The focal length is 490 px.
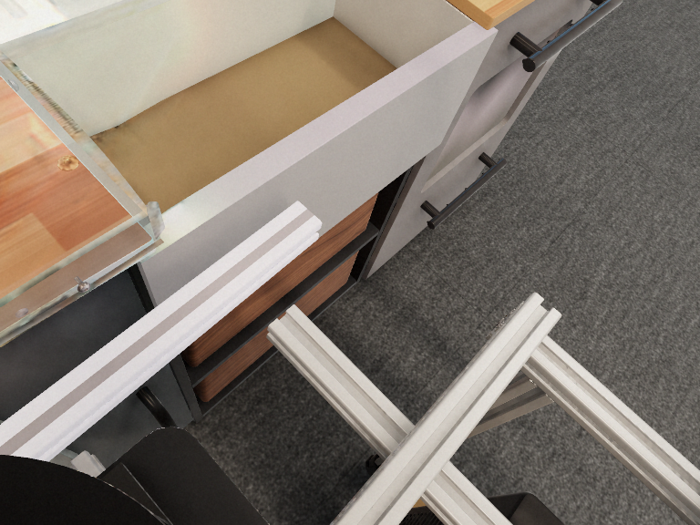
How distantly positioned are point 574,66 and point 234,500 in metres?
1.394

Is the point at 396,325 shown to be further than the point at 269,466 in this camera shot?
Yes

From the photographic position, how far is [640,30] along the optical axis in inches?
55.44

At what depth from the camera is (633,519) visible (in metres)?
0.749

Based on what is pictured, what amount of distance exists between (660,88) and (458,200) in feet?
3.010

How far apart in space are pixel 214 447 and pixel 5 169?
0.531 m

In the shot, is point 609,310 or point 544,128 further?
point 544,128

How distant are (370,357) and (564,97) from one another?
842 millimetres

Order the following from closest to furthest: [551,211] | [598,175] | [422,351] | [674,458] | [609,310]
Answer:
[674,458], [422,351], [609,310], [551,211], [598,175]

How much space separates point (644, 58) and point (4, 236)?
1568 millimetres

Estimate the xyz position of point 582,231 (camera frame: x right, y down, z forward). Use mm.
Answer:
(474, -64, 1006)

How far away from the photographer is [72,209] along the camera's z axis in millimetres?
250

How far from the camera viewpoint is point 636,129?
119.3 centimetres

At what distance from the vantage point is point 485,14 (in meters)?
0.400

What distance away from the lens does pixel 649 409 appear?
842 millimetres

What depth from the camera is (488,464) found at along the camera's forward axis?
2.452ft

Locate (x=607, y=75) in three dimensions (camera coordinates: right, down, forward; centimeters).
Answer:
(66.5, -48.4, 127.7)

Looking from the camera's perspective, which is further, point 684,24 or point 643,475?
point 684,24

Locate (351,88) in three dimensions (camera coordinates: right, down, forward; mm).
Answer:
(1, -164, 468)

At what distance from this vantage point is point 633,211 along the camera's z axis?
1.059m

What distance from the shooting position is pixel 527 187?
3.395ft

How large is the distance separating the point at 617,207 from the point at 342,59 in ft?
2.684

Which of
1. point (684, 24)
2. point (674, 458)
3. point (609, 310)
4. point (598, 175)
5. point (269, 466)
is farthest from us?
point (684, 24)
